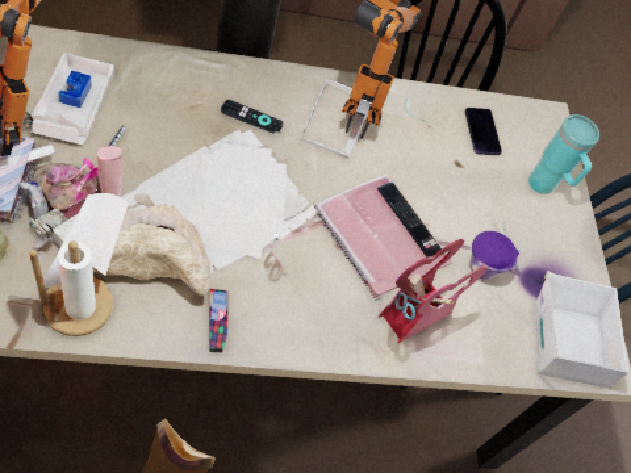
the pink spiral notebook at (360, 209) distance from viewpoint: 1.9 m
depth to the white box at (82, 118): 1.9 m
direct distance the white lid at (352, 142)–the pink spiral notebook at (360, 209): 0.2 m
